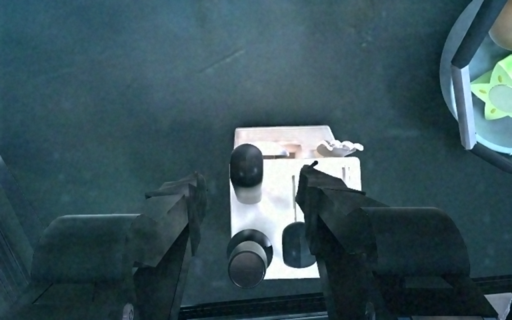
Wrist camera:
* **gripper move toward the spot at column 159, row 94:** left by 7.3 cm; up by 0.6 cm; forward by 15.0 cm
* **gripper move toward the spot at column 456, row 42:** right by 12.5 cm; up by 4.7 cm; forward by 10.3 cm
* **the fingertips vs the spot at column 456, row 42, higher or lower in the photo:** lower
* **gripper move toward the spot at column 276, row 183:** right by 1.3 cm; down by 2.0 cm; forward by 4.3 cm
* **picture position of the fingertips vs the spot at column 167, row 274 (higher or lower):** higher
